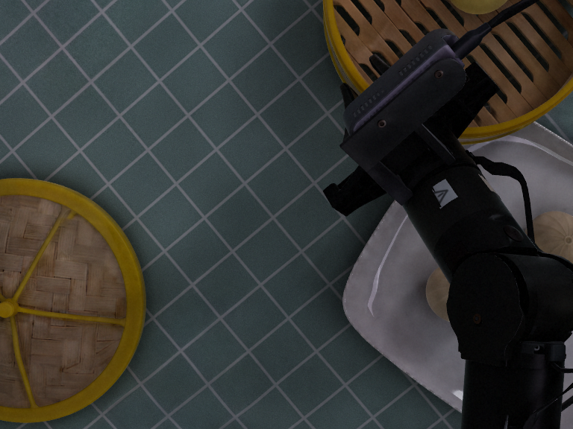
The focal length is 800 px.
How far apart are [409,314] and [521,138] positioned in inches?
7.02

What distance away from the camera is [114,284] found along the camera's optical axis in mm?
703

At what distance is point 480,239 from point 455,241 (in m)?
0.016

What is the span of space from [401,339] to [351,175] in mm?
184

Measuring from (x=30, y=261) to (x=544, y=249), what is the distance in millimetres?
434

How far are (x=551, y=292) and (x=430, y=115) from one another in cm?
12.8

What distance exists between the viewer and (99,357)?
0.709 metres

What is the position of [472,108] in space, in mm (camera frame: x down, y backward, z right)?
(-75, -566, 132)

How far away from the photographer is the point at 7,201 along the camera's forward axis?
0.702 m

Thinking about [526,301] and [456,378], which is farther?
[456,378]

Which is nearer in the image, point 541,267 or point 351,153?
point 541,267

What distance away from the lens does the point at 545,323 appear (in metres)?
0.456

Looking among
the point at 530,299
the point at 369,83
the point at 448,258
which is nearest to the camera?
the point at 530,299

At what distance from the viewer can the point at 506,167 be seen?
54.2cm

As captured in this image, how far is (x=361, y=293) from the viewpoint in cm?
68.2

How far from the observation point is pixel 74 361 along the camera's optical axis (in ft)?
2.317

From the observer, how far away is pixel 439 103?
48.7 centimetres

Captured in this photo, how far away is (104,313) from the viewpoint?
704mm

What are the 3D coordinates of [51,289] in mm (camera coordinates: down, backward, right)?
(65, -693, -204)

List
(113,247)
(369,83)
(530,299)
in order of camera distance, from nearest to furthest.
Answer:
1. (530,299)
2. (369,83)
3. (113,247)

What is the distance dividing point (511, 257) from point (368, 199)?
0.498ft

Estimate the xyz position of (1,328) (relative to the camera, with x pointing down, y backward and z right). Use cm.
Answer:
(10.0, -69.5, -24.7)
